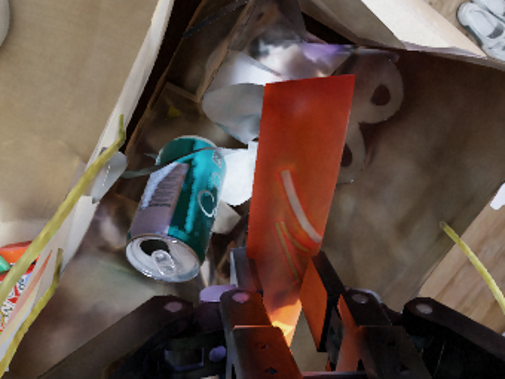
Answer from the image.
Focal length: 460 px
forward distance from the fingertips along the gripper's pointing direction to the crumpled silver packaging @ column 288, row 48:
25.1cm
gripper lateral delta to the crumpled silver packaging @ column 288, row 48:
4.7cm right
